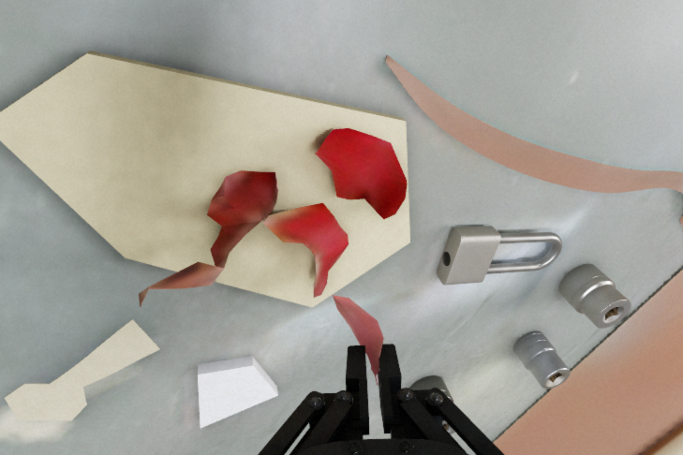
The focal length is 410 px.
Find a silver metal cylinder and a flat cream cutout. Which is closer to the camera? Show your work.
Silver metal cylinder: at (541, 359), depth ≈ 39.5 cm
Flat cream cutout: at (52, 399), depth ≈ 29.1 cm
Comparison: 29.1 < 39.5
Closer: flat cream cutout
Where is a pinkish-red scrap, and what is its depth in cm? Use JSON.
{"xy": [355, 319], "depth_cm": 17.2}
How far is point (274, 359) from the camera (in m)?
0.33
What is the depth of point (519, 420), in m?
0.53
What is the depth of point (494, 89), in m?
0.25
